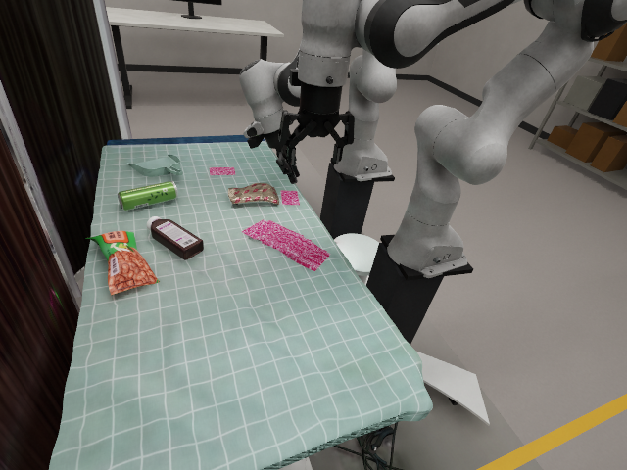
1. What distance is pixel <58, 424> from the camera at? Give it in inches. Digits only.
34.6
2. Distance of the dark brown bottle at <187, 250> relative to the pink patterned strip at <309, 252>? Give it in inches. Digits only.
12.1
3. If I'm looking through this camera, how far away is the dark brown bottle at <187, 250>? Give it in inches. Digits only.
33.5
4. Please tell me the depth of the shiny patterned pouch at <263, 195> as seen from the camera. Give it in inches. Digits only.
43.0
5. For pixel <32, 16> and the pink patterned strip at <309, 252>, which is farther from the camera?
pixel <32, 16>
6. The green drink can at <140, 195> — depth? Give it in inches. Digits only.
38.7
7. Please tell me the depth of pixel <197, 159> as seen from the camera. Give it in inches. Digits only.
50.6
